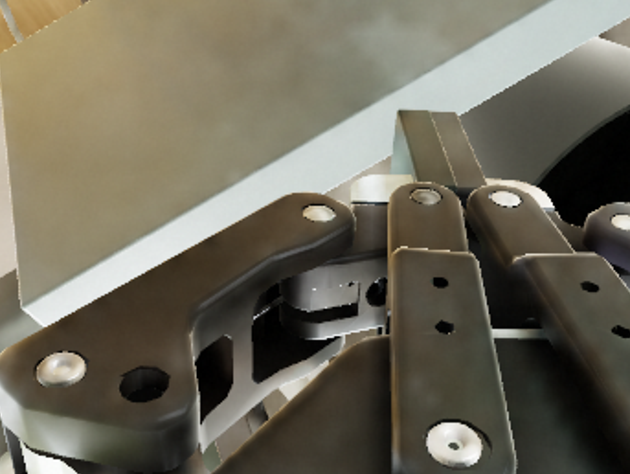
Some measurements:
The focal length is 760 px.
Given the surface at x=364, y=381 and the surface at x=351, y=169, return the one farther from the camera.
The more distant is the surface at x=351, y=169.
farther from camera: the surface at x=285, y=41 or the surface at x=212, y=355?
It would be the surface at x=285, y=41.
I'm trying to figure out if the surface at x=160, y=324 or the surface at x=397, y=221 is closer to the camera. Which?
I'd say the surface at x=160, y=324.
Depth of the surface at x=506, y=283 from the viewer? I need it in centimeters.
Depth: 11.0 centimetres.
